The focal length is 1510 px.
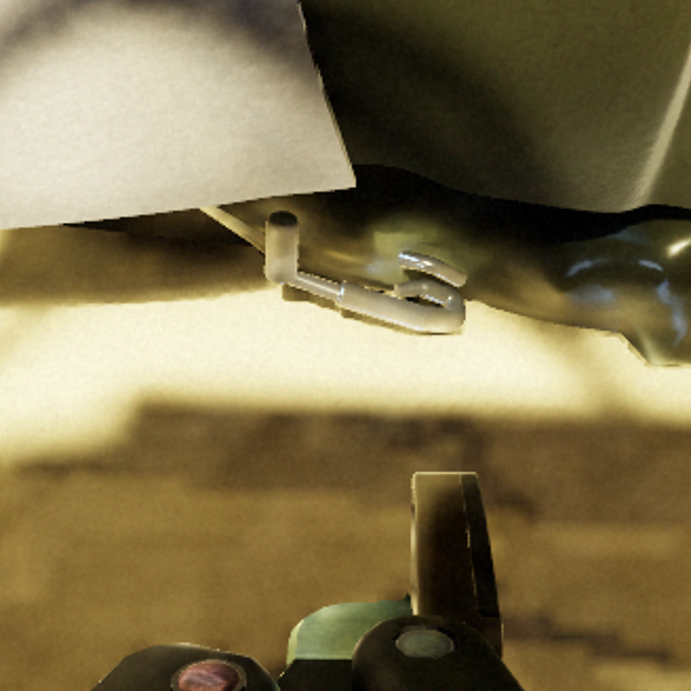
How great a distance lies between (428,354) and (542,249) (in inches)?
1.10

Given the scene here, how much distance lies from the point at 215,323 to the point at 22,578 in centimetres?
6.9

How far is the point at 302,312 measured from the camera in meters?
0.268

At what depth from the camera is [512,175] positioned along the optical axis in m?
0.205

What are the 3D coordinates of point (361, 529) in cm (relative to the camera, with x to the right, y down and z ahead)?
(0.2, 2.7, 22.3)

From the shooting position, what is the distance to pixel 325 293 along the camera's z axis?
0.252 metres

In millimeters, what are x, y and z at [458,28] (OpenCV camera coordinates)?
(13, -37, 179)

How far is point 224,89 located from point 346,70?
0.051 ft

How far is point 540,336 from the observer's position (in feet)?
0.886

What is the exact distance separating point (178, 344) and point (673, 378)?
86mm

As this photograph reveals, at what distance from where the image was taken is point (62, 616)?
0.203m

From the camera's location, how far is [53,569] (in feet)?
0.689

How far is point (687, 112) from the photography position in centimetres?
20.9

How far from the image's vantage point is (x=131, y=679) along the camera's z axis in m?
0.118

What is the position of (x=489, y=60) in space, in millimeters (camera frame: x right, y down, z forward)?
(18, -35, 184)

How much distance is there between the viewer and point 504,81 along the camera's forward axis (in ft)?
0.615

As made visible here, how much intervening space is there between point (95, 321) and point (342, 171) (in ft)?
0.262
